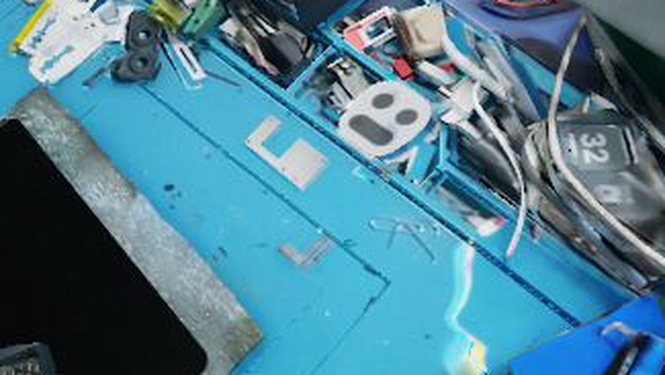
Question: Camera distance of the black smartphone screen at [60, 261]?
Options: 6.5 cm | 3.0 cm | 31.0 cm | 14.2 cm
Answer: 31.0 cm

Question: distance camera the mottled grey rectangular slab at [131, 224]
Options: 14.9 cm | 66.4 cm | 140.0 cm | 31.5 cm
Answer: 31.5 cm

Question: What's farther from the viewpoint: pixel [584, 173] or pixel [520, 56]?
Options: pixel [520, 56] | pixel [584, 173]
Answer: pixel [520, 56]

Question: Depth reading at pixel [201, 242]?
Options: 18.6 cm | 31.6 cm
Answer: 31.6 cm

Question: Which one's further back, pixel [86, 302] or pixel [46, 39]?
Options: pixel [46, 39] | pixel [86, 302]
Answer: pixel [46, 39]

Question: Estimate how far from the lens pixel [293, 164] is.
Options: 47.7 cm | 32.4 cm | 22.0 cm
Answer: 32.4 cm

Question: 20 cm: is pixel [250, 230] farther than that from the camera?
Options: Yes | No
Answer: Yes

